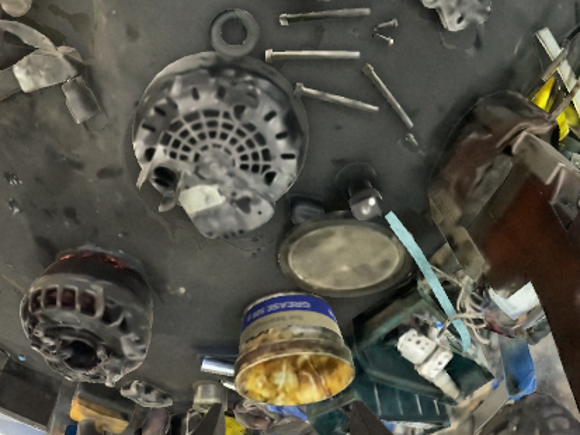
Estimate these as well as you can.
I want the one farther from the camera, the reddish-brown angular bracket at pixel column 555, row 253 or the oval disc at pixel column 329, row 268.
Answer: The oval disc.
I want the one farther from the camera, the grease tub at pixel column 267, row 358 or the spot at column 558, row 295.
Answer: The grease tub at pixel column 267, row 358.
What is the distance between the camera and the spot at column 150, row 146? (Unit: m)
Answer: 0.238 metres.
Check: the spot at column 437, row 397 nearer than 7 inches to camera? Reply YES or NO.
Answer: NO.
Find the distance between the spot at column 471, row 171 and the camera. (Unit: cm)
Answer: 23.6 centimetres.
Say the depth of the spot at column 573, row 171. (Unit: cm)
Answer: 18.0 centimetres.
